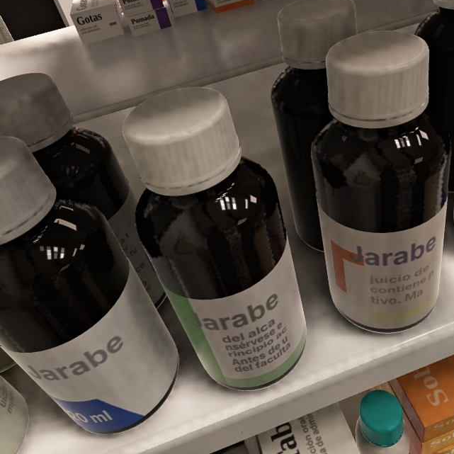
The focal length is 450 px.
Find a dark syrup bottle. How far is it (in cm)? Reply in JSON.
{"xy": [220, 275], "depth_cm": 13.6}
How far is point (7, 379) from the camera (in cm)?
20.6
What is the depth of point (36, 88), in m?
0.16
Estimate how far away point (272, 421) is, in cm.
18.6
